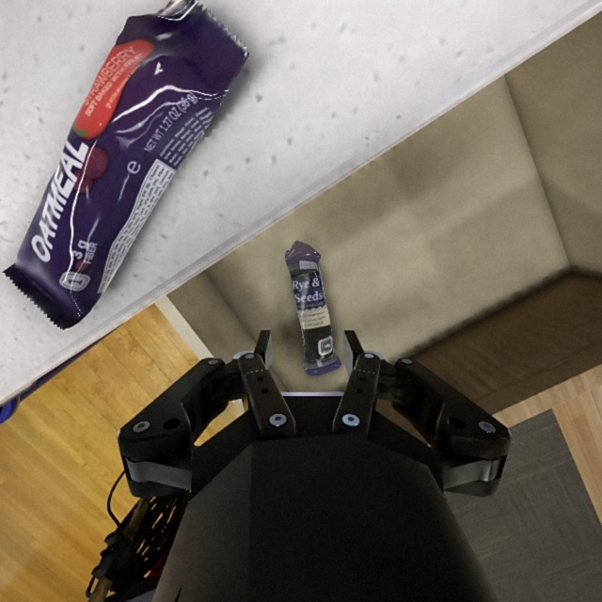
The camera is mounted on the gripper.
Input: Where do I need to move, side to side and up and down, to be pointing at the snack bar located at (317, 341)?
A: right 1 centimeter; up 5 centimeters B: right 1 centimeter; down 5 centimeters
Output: B
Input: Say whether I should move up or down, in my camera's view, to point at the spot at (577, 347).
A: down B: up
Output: A
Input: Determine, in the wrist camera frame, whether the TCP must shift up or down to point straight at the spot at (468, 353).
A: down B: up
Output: A
